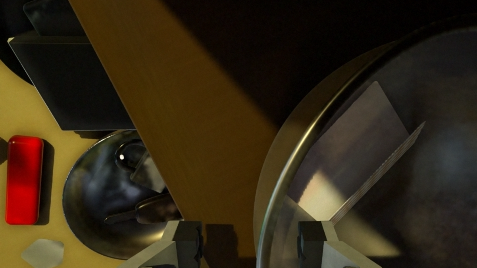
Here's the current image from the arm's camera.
The side-to-side move that centers the gripper on the red rounded box @ (25,166) is 0.171 m left.
The lateral move that lines the hand up with the car key @ (158,212) is 0.087 m left.
The car key @ (158,212) has a depth from the camera of 0.313 m.
The gap between the jaw tips and the point at (224,161) is about 0.055 m.
To be level with the point at (84,173), the gripper must still advance 0.126 m.
To grasp the point at (84,173), the jaws have to slide left.
The off-center distance of the point at (455,206) from the gripper centerline is 0.149 m right.
The red rounded box @ (25,166) sits 0.254 m from the camera.
